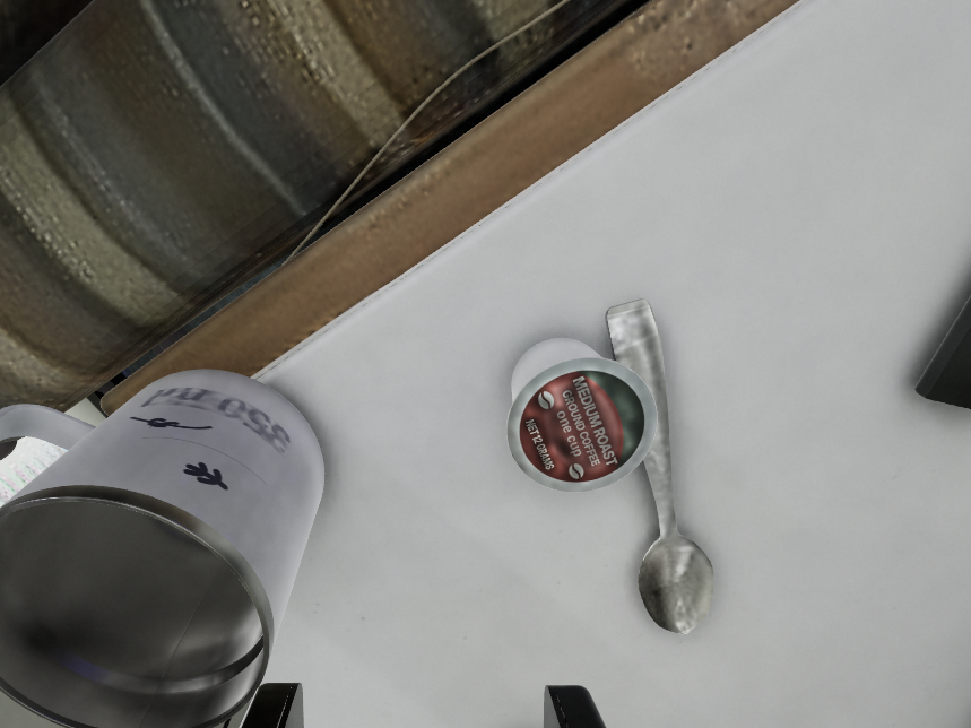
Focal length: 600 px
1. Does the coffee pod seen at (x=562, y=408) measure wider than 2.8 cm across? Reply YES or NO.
YES
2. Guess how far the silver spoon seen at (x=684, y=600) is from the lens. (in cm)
Maybe 27.8 cm.
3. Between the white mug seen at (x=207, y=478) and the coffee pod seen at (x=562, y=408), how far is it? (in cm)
~11.2 cm
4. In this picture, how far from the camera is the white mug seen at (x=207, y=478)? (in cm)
Depth: 17.1 cm.
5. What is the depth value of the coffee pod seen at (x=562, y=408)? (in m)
Its depth is about 0.195 m.
